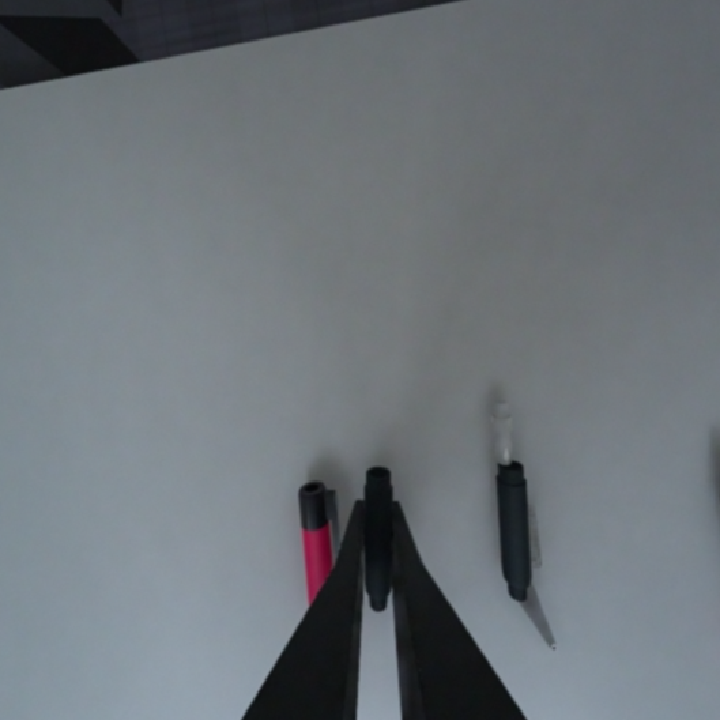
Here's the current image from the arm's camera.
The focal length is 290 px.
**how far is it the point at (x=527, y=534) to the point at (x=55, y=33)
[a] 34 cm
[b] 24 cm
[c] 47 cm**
[a]

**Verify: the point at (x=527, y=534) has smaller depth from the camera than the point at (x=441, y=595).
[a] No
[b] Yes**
[a]

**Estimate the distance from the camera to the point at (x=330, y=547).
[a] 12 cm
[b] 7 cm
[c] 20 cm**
[a]

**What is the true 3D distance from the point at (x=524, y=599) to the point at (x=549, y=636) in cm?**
1 cm

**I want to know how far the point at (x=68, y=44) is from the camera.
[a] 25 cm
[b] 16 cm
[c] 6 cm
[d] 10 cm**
[b]

